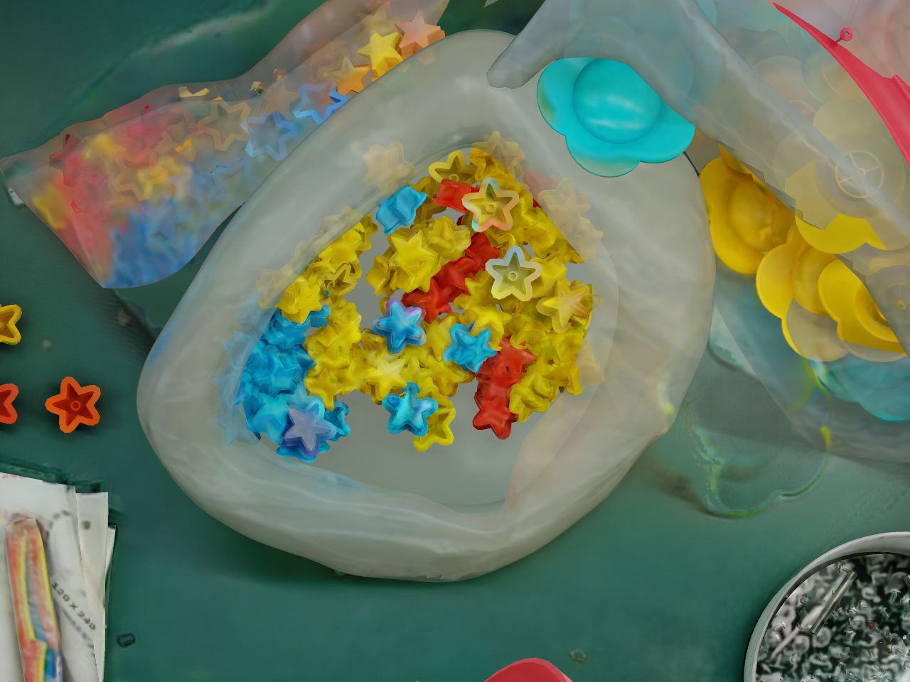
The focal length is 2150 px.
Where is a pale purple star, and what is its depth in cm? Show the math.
Pixel: (302, 425)
Opposite edges: (304, 453), (316, 400)
Size in the image = √((316 − 304)² + (453 − 400)²) = 54 px
Actual size ≈ 2.6 cm
Distance from the camera = focal length × actual size ÷ size in the image = 2150 × 2.6 ÷ 54 = 103.5 cm
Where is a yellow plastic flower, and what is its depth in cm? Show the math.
Pixel: (843, 226)
Opposite edges: (802, 235), (875, 231)
Size in the image = √((875 − 802)² + (235 − 231)²) = 73 px
Actual size ≈ 3.4 cm
Distance from the camera = focal length × actual size ÷ size in the image = 2150 × 3.4 ÷ 73 = 100.1 cm
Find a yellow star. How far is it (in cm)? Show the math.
Pixel: (510, 266)
Opposite edges: (509, 248), (521, 301)
Size in the image = √((521 − 509)² + (301 − 248)²) = 54 px
Actual size ≈ 2.6 cm
Distance from the camera = focal length × actual size ÷ size in the image = 2150 × 2.6 ÷ 54 = 103.5 cm
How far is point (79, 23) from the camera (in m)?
1.091
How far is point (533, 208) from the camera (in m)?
1.046
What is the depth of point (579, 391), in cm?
104.0
